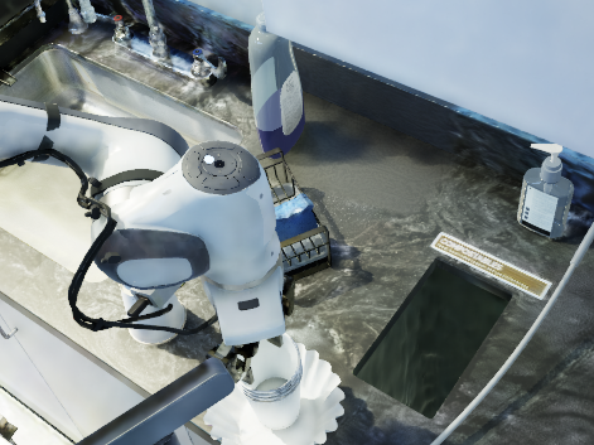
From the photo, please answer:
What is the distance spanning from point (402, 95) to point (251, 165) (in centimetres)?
65.7

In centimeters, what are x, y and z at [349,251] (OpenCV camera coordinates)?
(8.1, 4.5, 129.3)

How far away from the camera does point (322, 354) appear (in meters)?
1.185

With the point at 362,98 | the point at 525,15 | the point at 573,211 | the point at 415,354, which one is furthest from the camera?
the point at 415,354

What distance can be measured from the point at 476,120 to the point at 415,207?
0.537 ft

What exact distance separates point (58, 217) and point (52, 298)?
13.33 inches

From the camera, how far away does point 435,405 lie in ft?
5.917

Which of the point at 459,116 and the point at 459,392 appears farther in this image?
the point at 459,116

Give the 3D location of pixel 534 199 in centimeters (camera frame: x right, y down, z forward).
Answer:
(34.4, -3.3, 122.9)

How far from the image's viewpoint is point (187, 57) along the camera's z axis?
158.3cm

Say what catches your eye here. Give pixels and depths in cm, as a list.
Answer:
- black sponge holder (327, 264): 127.9 cm
- white cable (510, 362): 109.9 cm
- small pump bottle (550, 189): 119.8 cm
- clear dish soap bottle (278, 91): 132.0 cm

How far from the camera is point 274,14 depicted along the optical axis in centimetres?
89.8

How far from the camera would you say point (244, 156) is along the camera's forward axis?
0.770m

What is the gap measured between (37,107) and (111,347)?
0.517m

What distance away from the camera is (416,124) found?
1.399m

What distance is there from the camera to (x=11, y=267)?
133.7 cm

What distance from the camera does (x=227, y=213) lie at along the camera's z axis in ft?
2.473

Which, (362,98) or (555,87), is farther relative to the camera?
(362,98)
